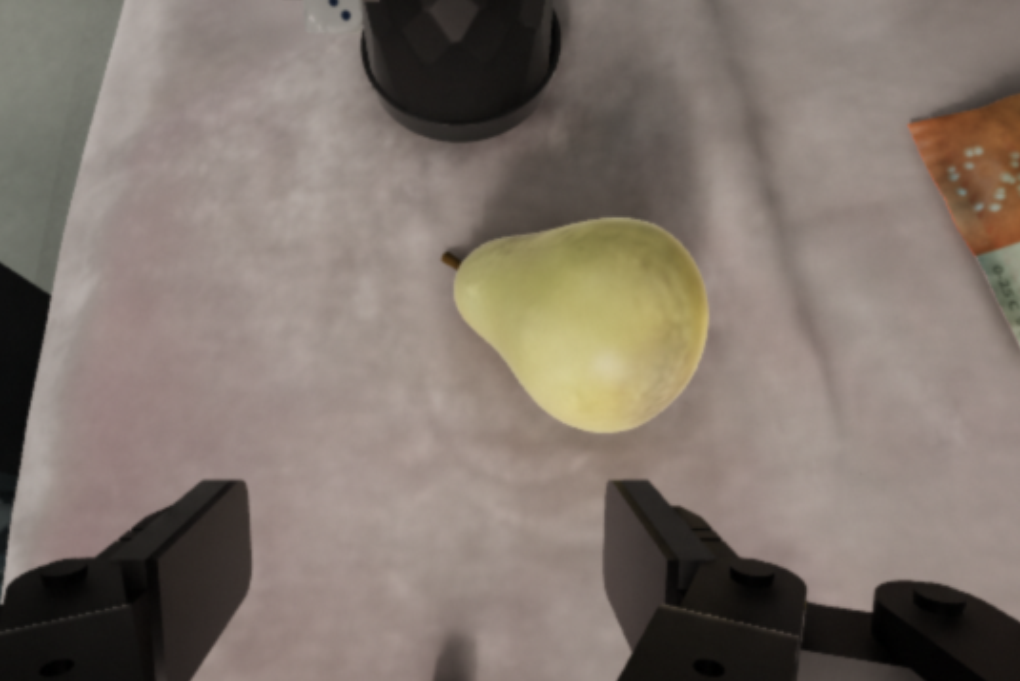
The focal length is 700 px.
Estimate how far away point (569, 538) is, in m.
0.244
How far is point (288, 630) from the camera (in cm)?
23.8
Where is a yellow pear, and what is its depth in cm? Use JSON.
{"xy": [607, 317], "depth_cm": 20.1}
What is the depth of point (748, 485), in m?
0.246
